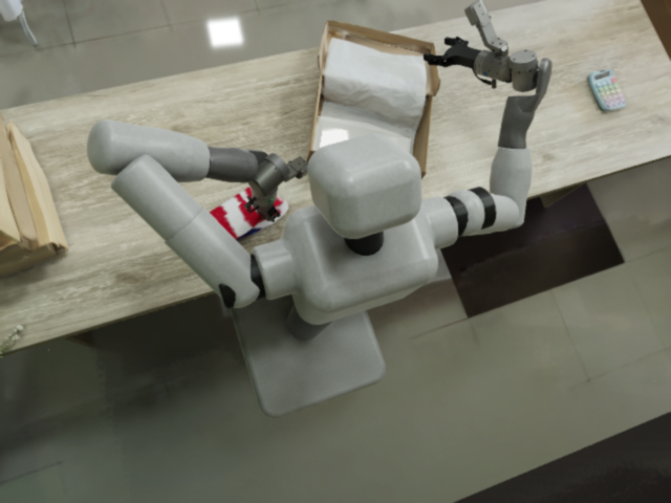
- how far is pixel (108, 136) from the white sheet seen at (393, 92) in real life
A: 0.84 meters
B: 0.42 meters
- A
- how about the white sheet seen at (393, 92), is it farther than 2 meters from the camera
A: No
B: Yes
- A
- please estimate depth for the light blue calculator seen at (608, 92)
A: 1.67 meters
B: 2.43 meters
- A
- Where along the depth axis is pixel (287, 147), counting from the camera?
A: 2.53 meters
B: 1.47 meters
- B
- Seen from the camera, which is farther off, pixel (368, 208) or pixel (563, 179)?
A: pixel (563, 179)
B: pixel (368, 208)
- A
- Give me the depth of pixel (23, 157).
A: 2.65 meters
B: 1.25 meters
C: 0.59 meters
- B
- I'd like the distance from the camera to pixel (504, 17).
A: 1.71 meters
B: 3.21 meters
- A
- What's the depth to pixel (108, 136)?
A: 0.83 meters
B: 1.80 meters
- A
